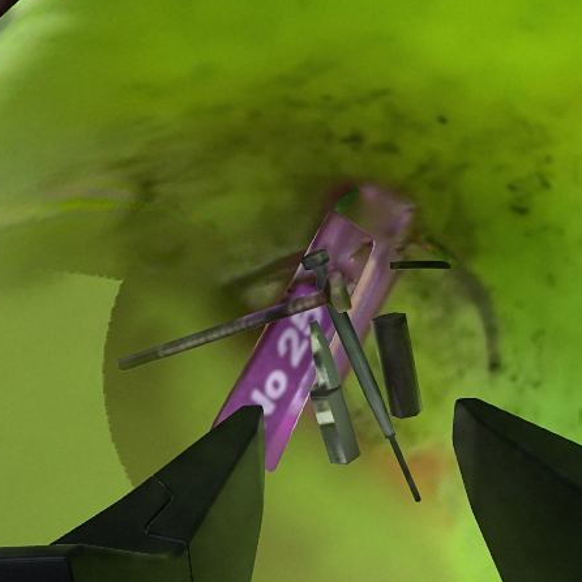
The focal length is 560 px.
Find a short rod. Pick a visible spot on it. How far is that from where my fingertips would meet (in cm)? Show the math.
Where the fingertips would meet: at (358, 426), depth ≈ 11.2 cm
Short rod: at (402, 386), depth ≈ 14.9 cm
Forward = object depth - fingertip depth = 14.9 - 11.2 = 3.7 cm
Right of the fingertips ≈ 1.5 cm
Down from the fingertips ≈ -0.5 cm
Total distance = √(forward² + right² + down²) = √(3.7² + 1.5² + (-0.5)²) = 4.0 cm
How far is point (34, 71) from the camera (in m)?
0.08
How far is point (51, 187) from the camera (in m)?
0.10
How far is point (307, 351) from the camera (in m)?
0.15
